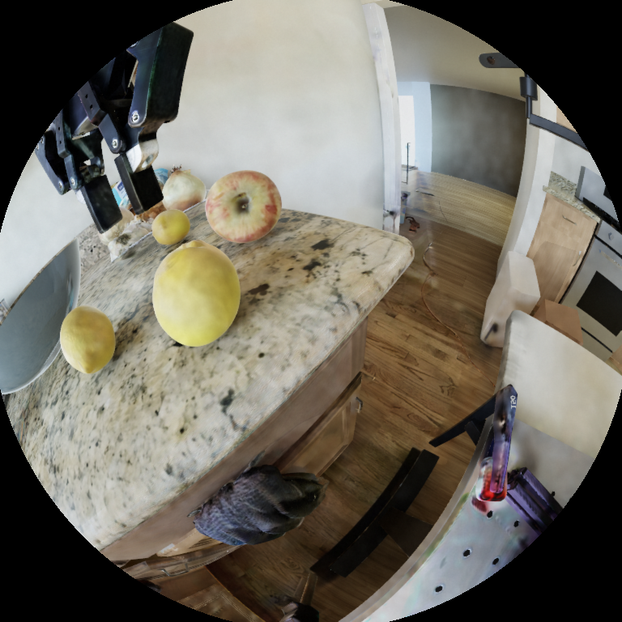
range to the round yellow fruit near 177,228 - 27 cm
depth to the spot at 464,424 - 20 cm
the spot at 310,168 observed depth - 84 cm
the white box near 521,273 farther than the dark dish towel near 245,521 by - 66 cm
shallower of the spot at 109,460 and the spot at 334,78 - the spot at 109,460
